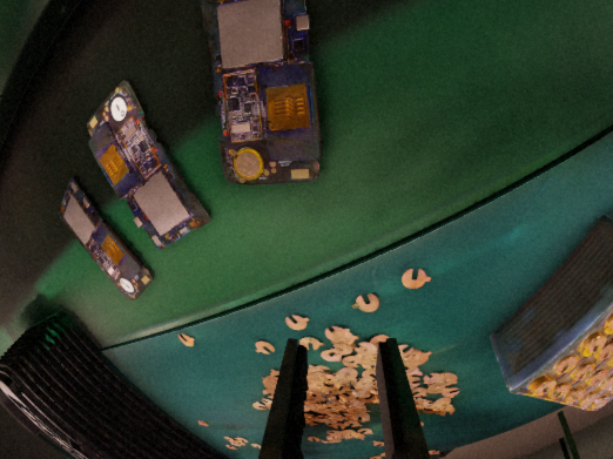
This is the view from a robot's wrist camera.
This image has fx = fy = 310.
As the gripper's camera sees it, which way, up or down, to aim at the dark circuit board at [120, 144]?
Answer: Up
The dark circuit board at [120, 144] sideways from the fingers: how far? No need to be exact. Say it as you would aloud.
Answer: Left by seventeen centimetres
the move, not forward, that aims the claw at point [58, 372]? No need to be exact. Say it as you would aloud.
Answer: Left by thirty-seven centimetres and down by twenty-one centimetres
After a 7 centimetres push forward along its pointing axis, is the end effector still shy of the dark circuit board at [120, 144]?
Answer: Yes
What is the full left/right, up/down, forward/back move of the jaws toward point [592, 36]? No need to be exact. Say it as you would aloud.
Answer: Right by seventeen centimetres, up by fifteen centimetres and forward by eight centimetres
